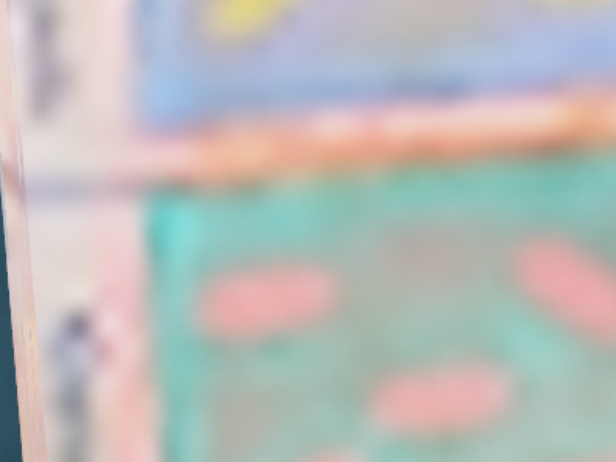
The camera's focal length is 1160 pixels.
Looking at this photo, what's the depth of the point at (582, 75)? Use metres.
Estimated at 0.120 m.
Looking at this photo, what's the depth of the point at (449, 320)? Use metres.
Estimated at 0.125 m.
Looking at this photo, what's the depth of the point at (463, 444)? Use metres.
Estimated at 0.127 m.
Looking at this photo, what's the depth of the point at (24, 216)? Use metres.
Estimated at 0.126 m.
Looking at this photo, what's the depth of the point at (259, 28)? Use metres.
Estimated at 0.121 m.
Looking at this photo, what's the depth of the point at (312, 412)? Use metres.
Estimated at 0.127 m.
